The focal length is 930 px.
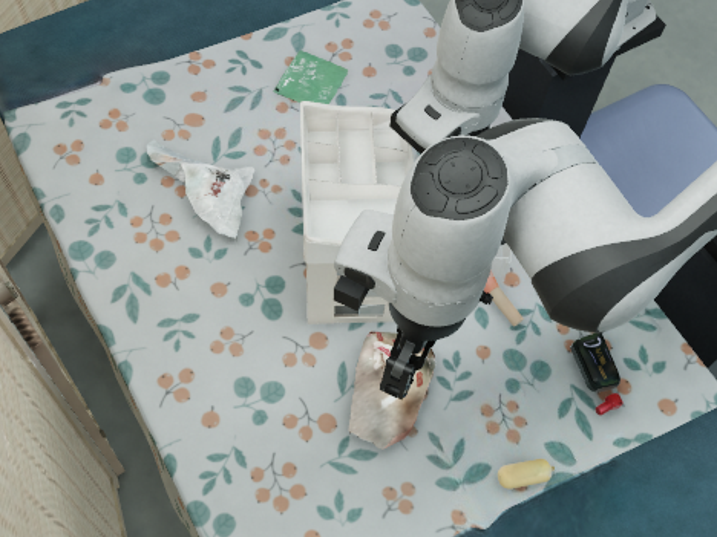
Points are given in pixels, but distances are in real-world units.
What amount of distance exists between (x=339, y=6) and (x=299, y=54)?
0.129 meters

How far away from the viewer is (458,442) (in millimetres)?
1252

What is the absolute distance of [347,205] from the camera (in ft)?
3.901

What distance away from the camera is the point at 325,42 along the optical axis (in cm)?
156.0

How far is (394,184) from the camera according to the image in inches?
47.54

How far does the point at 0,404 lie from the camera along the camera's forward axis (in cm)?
106.3

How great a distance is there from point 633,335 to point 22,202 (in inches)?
53.41

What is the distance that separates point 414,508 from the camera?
120.9cm

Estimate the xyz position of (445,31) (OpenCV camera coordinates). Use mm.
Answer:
(92, -252, 995)

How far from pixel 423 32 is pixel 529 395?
2.143 feet

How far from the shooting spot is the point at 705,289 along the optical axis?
143.9cm

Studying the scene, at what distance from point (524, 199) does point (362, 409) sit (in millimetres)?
571

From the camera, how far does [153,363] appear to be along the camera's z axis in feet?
4.204

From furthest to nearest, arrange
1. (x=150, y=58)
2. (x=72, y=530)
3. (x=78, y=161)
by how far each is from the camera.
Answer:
(x=150, y=58)
(x=78, y=161)
(x=72, y=530)

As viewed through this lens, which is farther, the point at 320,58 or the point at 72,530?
the point at 320,58

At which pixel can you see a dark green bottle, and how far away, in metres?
(598, 357), 1.286 metres

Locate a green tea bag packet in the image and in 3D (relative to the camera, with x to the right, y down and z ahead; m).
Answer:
(313, 84), at (-0.073, -0.298, 1.510)

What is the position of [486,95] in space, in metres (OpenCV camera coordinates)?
(0.143, -0.194, 1.049)
